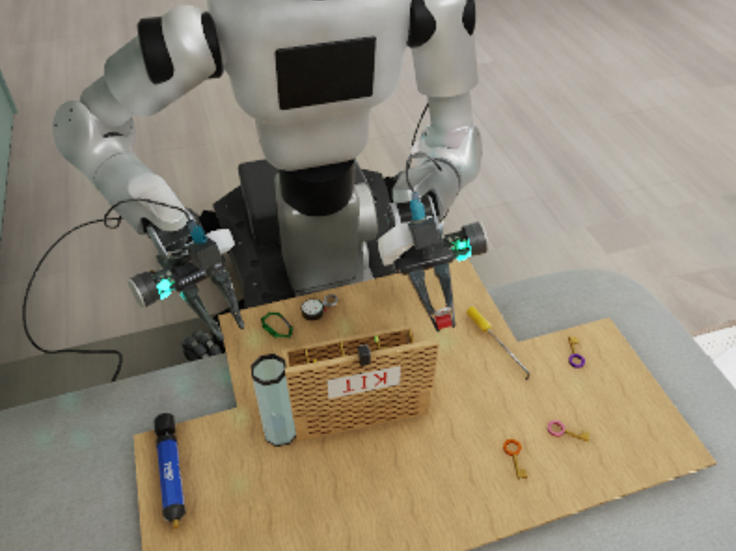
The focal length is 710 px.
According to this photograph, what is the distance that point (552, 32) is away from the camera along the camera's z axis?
8.214 feet

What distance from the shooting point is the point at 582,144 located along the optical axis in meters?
2.01

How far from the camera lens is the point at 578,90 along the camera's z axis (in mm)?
2218

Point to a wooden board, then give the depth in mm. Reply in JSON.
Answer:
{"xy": [351, 484], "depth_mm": 851}

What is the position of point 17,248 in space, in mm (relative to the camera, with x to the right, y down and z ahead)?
(-835, -67, 1741)

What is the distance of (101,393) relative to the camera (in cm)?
100.9

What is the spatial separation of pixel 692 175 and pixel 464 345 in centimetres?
122.9

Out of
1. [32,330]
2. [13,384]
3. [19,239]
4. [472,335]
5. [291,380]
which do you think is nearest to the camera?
[291,380]

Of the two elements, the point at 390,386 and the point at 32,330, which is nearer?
the point at 390,386

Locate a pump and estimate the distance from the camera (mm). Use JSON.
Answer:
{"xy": [166, 462], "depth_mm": 854}

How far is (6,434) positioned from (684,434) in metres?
0.87

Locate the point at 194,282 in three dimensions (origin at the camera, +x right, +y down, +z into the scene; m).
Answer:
(-0.220, 0.008, 0.920)

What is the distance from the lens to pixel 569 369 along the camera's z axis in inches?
37.78

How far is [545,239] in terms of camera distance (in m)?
1.72

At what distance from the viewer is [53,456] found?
91.7 centimetres

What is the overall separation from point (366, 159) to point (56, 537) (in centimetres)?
134.3

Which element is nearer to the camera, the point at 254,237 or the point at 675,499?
the point at 675,499

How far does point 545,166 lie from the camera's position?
6.343ft

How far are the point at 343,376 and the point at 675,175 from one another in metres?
1.45
